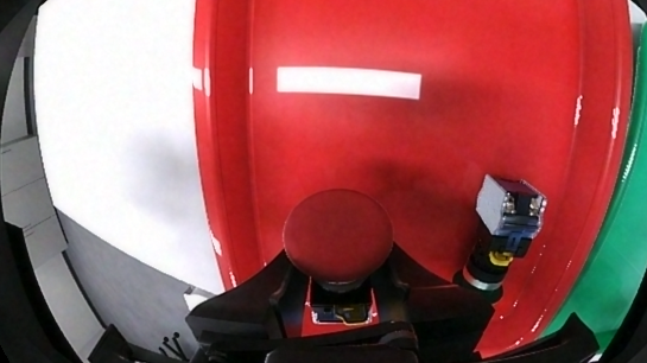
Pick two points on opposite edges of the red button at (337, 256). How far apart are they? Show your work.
True size: about 3.1 cm
Opposite edges: (288, 256), (387, 256)
Apparent size = 387 - 288 = 99 px
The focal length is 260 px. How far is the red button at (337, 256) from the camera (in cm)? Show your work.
Depth = focal length * true size / apparent size = 260 * 3.1 / 99 = 8.1 cm
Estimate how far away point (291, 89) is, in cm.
14.8
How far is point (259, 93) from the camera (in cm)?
15.2
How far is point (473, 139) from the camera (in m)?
0.137
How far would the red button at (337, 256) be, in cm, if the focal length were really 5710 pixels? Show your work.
Depth = focal length * true size / apparent size = 5710 * 3.1 / 99 = 178.8 cm
